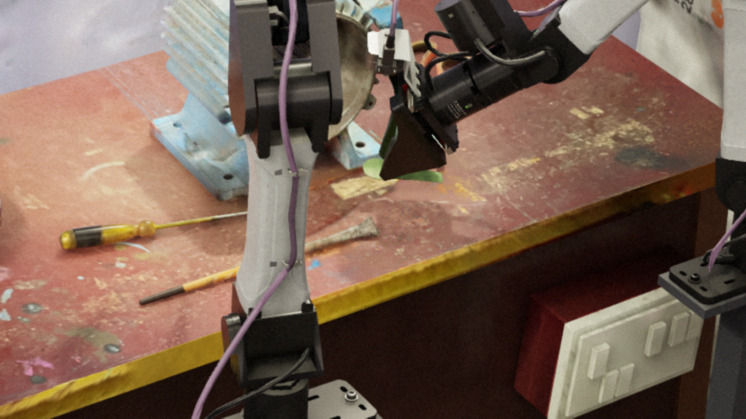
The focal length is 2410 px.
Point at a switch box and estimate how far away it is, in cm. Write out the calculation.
Position in the image: (627, 322)
Edges: (583, 275), (627, 396)
Span in pixels = √((627 − 583)² + (396 − 275)²) = 129 px
Physical span ≈ 15.6 cm
Depth = focal length × physical span / span in pixels = 2410 × 15.6 / 129 = 291.4 cm
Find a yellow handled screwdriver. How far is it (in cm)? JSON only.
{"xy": [148, 229], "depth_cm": 263.5}
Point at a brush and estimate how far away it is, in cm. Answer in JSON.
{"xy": [363, 228], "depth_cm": 267.1}
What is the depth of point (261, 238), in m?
2.221
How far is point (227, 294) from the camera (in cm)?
256.1
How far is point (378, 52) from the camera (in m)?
2.623
